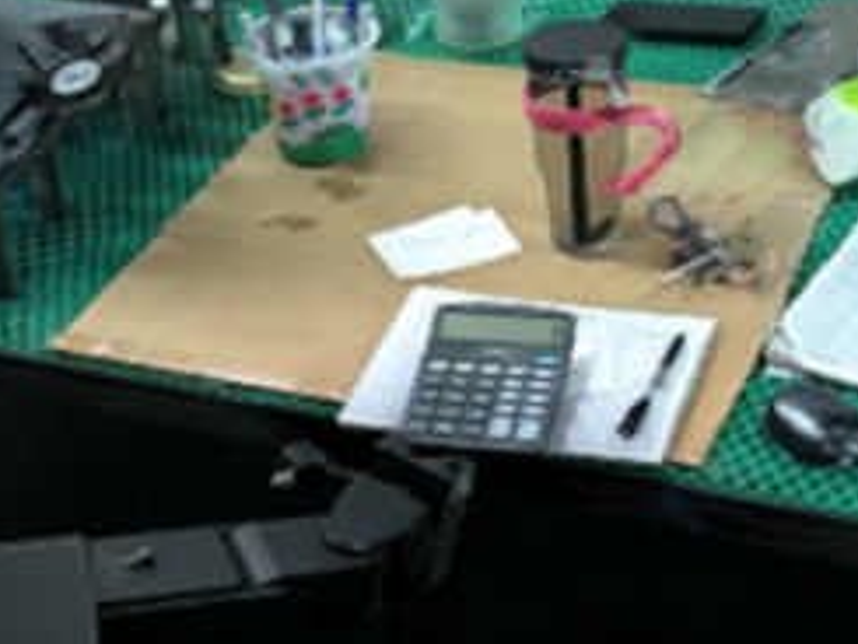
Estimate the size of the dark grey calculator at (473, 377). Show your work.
Actual size ≈ 12.2 cm
Edges: (417, 368), (562, 392)
Size in pixels = √((562 − 417)² + (392 − 368)²) = 147 px
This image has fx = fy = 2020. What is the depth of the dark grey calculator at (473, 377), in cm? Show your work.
Depth = focal length × actual size / size in pixels = 2020 × 12.2 / 147 = 167.6 cm
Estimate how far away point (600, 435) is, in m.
1.568
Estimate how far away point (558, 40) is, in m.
1.745
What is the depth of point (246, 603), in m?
1.331
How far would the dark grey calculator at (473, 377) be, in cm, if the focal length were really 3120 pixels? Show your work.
Depth = focal length × actual size / size in pixels = 3120 × 12.2 / 147 = 258.9 cm
